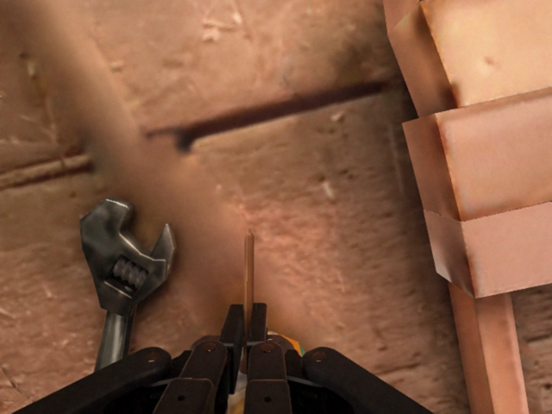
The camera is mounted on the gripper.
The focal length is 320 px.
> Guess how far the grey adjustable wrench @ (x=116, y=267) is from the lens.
19.3 centimeters or so.
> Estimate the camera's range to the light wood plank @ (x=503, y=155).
The light wood plank @ (x=503, y=155) sits about 13.3 centimeters away.
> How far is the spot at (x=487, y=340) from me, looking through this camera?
Estimated at 18.1 centimeters.
